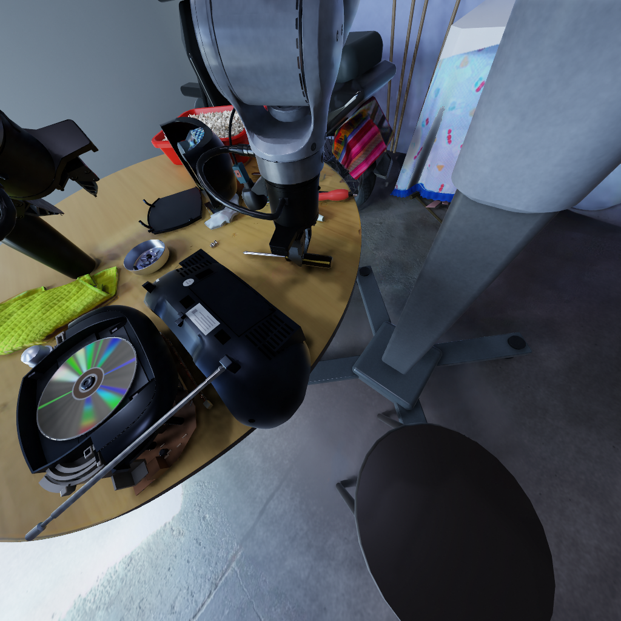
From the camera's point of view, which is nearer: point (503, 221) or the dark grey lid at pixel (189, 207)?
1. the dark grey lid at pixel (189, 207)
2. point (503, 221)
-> 2. point (503, 221)
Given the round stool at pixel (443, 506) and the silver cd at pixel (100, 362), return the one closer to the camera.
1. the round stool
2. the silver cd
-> 2. the silver cd
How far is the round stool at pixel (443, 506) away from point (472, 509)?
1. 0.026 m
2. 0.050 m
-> 2. 0.050 m
